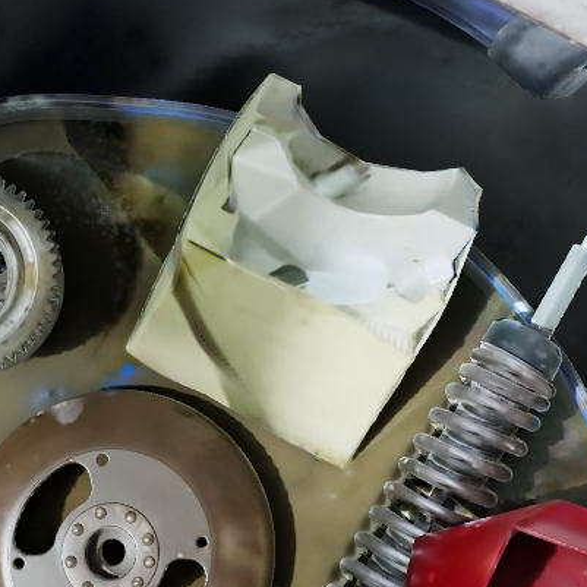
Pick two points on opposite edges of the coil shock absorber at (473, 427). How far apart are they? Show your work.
Real span ≈ 4.8 cm
Endpoints: (439, 407), (520, 456)
Span in pixels = sqrt((520 - 439)^2 + (456 - 407)^2) = 95 px
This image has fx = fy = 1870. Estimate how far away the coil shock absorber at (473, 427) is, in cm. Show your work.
Depth = focal length * real span / span in pixels = 1870 * 4.8 / 95 = 94.5 cm
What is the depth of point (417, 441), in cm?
94.9
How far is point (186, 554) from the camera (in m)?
0.925
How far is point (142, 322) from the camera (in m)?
0.981
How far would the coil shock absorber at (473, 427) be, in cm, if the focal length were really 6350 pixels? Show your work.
Depth = focal length * real span / span in pixels = 6350 * 4.8 / 95 = 320.8 cm
